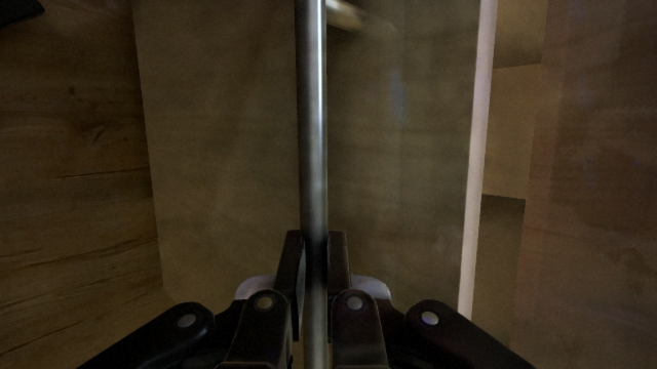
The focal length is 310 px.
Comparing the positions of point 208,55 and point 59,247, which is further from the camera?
point 59,247

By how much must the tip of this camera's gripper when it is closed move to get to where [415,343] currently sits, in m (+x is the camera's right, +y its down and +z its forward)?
(0.026, 0.011, -0.054)

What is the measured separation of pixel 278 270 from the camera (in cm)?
10.1

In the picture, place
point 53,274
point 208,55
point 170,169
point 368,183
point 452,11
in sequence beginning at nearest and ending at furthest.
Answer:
point 452,11 → point 368,183 → point 208,55 → point 170,169 → point 53,274

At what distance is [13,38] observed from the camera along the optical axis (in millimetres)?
490

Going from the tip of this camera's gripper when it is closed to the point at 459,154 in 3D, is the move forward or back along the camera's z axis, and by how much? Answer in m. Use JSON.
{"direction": "back", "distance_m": 0.021}

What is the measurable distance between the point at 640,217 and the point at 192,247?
0.965ft

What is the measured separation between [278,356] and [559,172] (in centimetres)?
18.1

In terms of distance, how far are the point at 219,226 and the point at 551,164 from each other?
0.22m

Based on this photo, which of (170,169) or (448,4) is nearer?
(448,4)

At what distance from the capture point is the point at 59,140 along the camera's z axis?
544 millimetres

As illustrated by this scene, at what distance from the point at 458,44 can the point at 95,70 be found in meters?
0.68

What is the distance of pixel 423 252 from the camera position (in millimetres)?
123

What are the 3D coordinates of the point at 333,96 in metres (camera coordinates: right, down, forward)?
(0.002, -0.040, 0.142)

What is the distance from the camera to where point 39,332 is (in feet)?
1.82

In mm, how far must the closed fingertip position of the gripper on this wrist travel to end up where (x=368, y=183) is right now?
35

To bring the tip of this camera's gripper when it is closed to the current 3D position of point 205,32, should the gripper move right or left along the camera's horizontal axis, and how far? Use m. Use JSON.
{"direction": "left", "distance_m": 0.075}

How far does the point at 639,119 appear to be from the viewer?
151 millimetres

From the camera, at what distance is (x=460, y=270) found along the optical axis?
11.4 centimetres

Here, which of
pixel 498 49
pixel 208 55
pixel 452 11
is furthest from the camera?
pixel 498 49

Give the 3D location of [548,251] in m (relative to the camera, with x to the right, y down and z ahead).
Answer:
(0.129, 0.039, 0.184)

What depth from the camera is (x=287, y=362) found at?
3.52 inches

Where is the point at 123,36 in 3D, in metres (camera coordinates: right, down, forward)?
(-0.388, -0.281, 0.596)

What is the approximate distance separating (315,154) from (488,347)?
2.95 inches

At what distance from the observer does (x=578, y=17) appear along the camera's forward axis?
161 mm

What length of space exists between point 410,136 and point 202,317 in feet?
0.30
